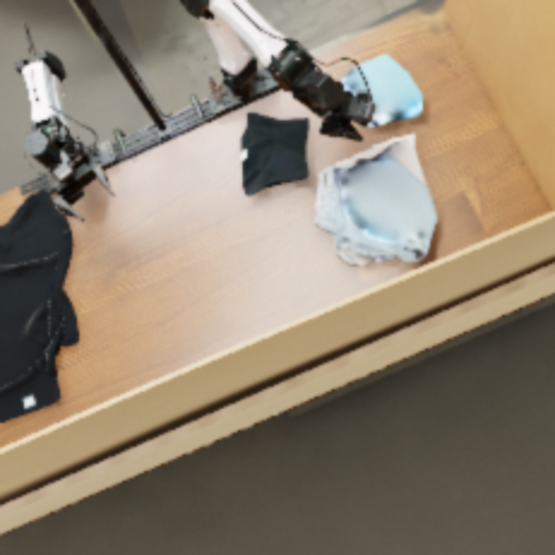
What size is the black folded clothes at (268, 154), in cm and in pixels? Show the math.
Real span: about 17.5 cm
Edges: (240, 154), (306, 154)
Apparent span = 306 - 240 = 66 px
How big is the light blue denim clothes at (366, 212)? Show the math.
Real span: about 27.9 cm
Edges: (315, 219), (434, 204)
Apparent span = sqrt((434 - 315)^2 + (219 - 204)^2) = 120 px
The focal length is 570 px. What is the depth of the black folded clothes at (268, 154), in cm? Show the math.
Distance from the camera = focal length * real span / apparent span = 570 * 17.5 / 66 = 151.1 cm
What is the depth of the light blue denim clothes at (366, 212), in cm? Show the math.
Distance from the camera = focal length * real span / apparent span = 570 * 27.9 / 120 = 132.5 cm
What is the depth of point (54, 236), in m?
1.587
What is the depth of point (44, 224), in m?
1.607
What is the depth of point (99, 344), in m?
1.465
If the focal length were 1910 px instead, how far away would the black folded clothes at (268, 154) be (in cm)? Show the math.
Distance from the camera = focal length * real span / apparent span = 1910 * 17.5 / 66 = 506.4 cm
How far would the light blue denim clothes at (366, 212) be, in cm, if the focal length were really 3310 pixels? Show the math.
Distance from the camera = focal length * real span / apparent span = 3310 * 27.9 / 120 = 769.6 cm
